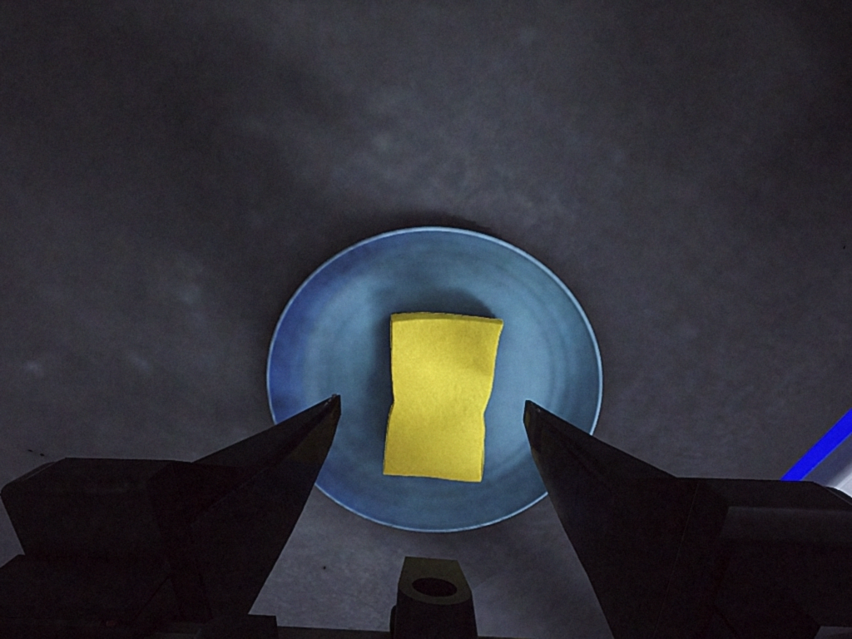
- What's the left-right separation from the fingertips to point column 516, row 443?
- 0.059 m right
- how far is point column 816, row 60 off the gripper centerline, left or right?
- 0.192 m right
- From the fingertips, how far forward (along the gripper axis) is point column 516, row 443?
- 0.058 m
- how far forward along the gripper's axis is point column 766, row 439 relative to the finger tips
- 0.062 m
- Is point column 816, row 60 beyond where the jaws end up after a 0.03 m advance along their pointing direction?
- yes
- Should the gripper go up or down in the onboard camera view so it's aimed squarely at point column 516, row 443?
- down
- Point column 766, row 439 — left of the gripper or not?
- no
